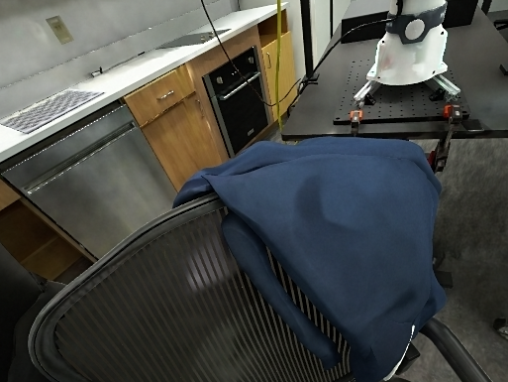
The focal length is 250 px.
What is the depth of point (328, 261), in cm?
29.0
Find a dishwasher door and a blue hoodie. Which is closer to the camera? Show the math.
Dishwasher door: at (116, 196), depth ~ 136.5 cm
Blue hoodie: at (363, 283), depth ~ 29.4 cm
Depths: 29.4 < 136.5
Answer: blue hoodie
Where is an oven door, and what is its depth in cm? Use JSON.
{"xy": [238, 102], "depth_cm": 189.0}
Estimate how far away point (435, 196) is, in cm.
32.0
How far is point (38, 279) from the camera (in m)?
0.789
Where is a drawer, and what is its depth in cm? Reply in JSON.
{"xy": [140, 101], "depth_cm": 134.3}
